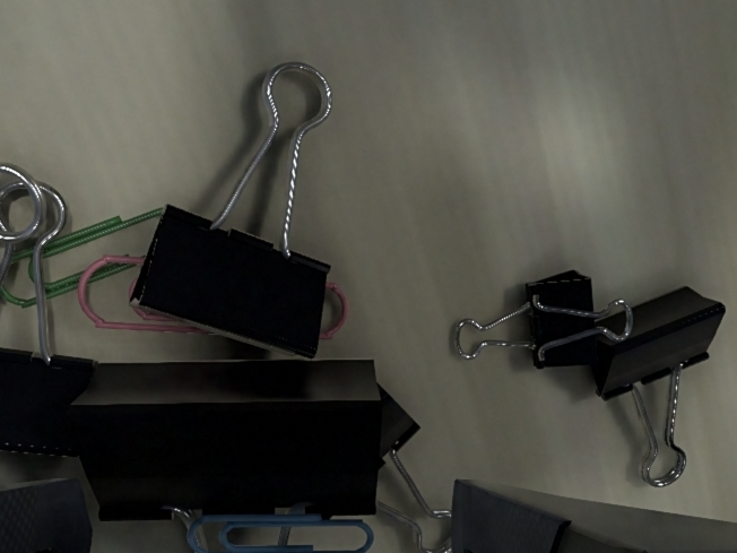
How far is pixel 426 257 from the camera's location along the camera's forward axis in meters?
0.15

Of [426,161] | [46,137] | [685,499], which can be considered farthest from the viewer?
[685,499]

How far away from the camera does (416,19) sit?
5.75 inches

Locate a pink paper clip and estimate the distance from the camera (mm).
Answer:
(148,327), 137 mm

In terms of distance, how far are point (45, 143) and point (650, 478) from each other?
0.497 ft

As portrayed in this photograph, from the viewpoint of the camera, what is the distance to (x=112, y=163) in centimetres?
13.4

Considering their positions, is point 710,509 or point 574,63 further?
point 710,509

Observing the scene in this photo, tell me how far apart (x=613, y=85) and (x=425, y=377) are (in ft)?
0.24

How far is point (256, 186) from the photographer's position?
14.2cm

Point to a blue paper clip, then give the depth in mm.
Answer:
(275, 520), 132 mm

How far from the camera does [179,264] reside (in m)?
0.13

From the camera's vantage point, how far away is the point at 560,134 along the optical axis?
0.522 feet

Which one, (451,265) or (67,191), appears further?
(451,265)

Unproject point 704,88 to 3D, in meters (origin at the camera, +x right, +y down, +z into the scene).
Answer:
(0.074, -0.041, 0.168)

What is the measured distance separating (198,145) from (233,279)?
0.088 ft

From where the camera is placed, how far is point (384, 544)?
0.536 ft

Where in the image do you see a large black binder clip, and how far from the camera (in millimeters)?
(120,422), 118 millimeters

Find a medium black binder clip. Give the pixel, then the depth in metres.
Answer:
(32,395), 0.127 metres

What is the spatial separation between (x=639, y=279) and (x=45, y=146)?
0.13 meters

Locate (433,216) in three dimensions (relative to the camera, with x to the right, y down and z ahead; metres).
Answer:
(0.013, -0.012, 0.154)

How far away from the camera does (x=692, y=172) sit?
171 mm
